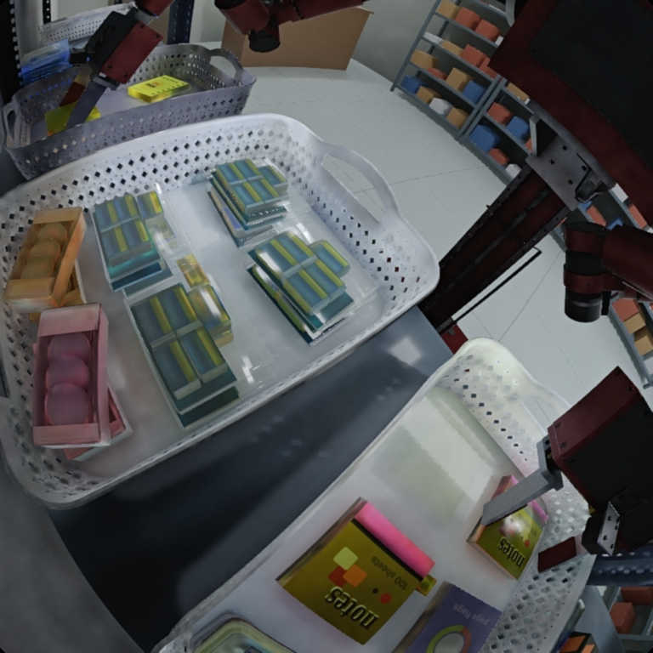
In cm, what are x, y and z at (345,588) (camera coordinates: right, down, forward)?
(1.3, 17.7, 16.2)

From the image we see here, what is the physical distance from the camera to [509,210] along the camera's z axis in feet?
2.044

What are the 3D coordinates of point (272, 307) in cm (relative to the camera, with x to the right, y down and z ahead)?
(-4.5, -1.6, 26.1)

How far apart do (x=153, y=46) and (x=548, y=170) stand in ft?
2.219

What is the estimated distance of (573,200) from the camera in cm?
44.4

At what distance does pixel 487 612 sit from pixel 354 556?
0.153m

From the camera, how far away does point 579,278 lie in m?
0.345

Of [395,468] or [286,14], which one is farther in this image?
[286,14]

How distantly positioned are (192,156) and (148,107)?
92mm

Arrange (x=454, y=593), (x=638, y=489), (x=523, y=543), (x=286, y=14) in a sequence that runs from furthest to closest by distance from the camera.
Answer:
(x=286, y=14)
(x=523, y=543)
(x=454, y=593)
(x=638, y=489)

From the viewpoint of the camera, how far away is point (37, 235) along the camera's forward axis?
17.5 cm

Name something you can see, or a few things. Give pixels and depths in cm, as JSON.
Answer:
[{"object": "note pack", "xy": [354, 583], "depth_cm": 16.5}, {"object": "eraser packet", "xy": [195, 305], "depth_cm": 20.3}, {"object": "pink box", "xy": [67, 386], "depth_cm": 14.3}]

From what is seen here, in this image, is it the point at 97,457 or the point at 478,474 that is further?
the point at 478,474

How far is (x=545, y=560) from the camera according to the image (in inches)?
7.40

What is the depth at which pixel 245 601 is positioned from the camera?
15.1 cm

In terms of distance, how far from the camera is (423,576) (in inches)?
7.00

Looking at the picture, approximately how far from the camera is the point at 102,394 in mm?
157

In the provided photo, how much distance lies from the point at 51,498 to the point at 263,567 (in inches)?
5.51
